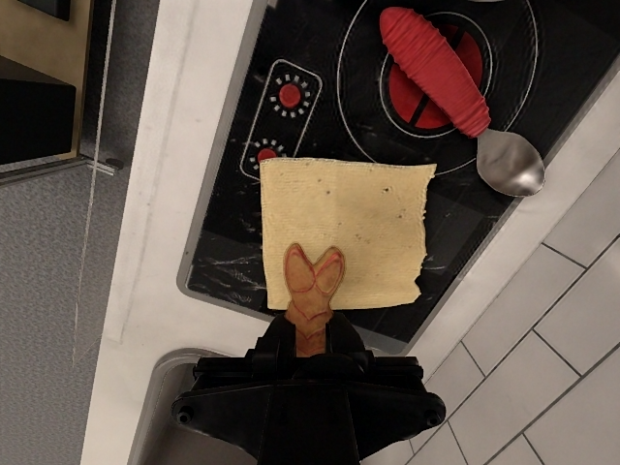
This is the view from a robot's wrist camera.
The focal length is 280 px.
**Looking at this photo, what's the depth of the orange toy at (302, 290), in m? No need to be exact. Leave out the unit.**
0.15

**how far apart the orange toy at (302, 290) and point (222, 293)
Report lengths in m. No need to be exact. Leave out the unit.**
0.09

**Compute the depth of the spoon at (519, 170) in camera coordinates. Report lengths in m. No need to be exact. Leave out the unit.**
0.17

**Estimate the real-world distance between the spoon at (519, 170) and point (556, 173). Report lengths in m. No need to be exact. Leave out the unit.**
0.03

